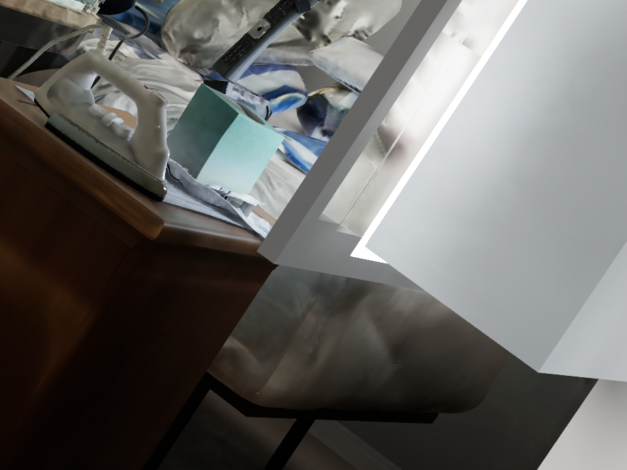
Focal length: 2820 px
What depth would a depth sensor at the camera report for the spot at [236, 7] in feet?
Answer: That's 17.9 feet.
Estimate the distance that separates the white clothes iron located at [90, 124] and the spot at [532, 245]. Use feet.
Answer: I'd say 2.2 feet.
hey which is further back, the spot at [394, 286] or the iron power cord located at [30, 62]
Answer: The spot at [394, 286].
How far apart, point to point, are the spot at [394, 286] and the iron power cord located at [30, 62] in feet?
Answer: About 3.3 feet, straight-line.
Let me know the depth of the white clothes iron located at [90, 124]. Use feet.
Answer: Roughly 13.4 feet.
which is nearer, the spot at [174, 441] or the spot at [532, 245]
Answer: The spot at [532, 245] is closest.
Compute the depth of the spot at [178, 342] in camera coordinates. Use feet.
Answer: Depth: 14.5 feet.
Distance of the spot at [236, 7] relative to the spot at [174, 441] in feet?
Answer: Best guess: 2.8 feet.
